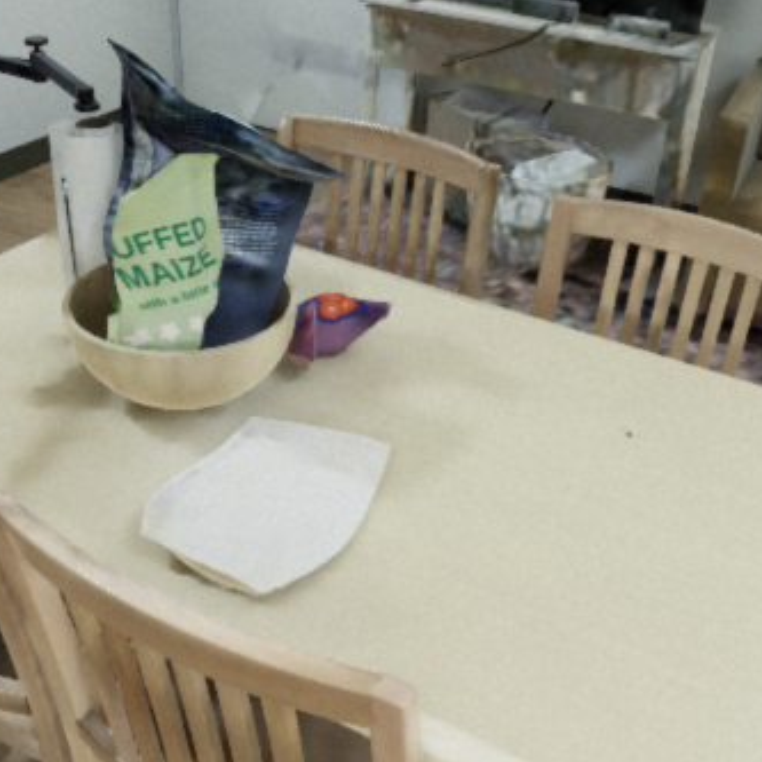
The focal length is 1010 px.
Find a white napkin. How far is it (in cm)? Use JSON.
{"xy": [316, 504], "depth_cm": 109.8}
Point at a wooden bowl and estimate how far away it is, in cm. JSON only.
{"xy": [168, 383], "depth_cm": 114.8}
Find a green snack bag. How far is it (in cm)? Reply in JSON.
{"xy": [156, 287], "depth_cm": 112.3}
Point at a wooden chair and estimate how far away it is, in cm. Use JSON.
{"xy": [401, 149], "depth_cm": 188.1}
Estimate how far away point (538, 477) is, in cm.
119.1
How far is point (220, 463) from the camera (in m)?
1.123
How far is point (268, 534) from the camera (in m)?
1.044
